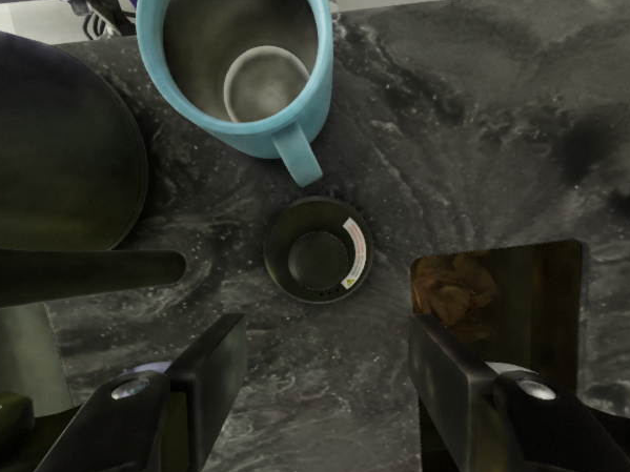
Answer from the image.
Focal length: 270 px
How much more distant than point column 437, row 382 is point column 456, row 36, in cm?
12.0 centimetres
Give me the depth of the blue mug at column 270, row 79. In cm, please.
18.9 centimetres
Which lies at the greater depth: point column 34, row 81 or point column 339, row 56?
Point column 339, row 56
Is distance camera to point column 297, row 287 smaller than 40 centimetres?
Yes
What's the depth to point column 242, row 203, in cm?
20.8 centimetres
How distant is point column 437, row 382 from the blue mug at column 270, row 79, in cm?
20.0 centimetres
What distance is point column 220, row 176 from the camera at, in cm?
20.5 centimetres
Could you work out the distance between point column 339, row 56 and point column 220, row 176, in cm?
12.2 centimetres
